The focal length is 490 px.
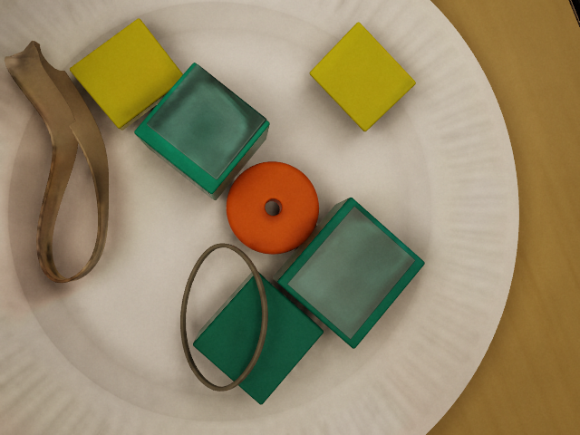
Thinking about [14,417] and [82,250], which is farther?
[82,250]

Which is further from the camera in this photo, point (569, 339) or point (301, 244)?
point (569, 339)

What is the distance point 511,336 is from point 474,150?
81mm

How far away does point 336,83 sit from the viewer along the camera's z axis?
185 mm

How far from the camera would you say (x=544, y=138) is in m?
0.21

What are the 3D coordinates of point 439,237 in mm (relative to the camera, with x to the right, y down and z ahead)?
(60, 8, 194)

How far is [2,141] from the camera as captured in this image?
17.6cm

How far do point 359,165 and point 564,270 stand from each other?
101 millimetres

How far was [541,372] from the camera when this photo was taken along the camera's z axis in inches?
8.15

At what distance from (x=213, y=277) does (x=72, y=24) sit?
0.11 metres

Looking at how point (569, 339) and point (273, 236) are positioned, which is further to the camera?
point (569, 339)

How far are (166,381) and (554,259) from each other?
0.558 feet

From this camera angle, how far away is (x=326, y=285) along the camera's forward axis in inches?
6.70

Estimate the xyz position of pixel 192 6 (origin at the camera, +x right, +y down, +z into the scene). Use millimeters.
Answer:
(-38, -83, 191)

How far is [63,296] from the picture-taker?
18.6cm

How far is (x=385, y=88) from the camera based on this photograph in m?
0.18

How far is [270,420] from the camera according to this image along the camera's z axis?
0.18 metres

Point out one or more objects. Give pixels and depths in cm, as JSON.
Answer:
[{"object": "thin rubber band", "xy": [236, 381], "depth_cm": 16.3}, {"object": "tan band", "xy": [55, 92], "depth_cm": 17.6}, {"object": "large teal block", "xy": [333, 275], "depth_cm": 17.1}, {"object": "orange ring block", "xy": [283, 178], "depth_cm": 18.7}, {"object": "yellow block", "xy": [115, 76], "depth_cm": 17.9}]
